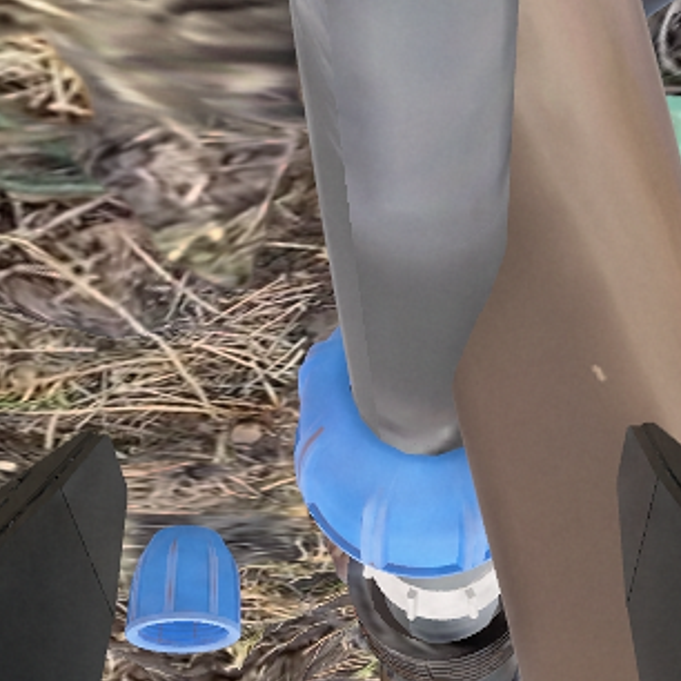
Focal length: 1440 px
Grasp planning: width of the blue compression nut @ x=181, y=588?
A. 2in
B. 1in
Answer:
A
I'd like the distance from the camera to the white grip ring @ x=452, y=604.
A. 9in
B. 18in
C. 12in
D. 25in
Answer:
C
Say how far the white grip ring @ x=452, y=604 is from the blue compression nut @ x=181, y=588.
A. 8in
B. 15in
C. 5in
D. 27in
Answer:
B
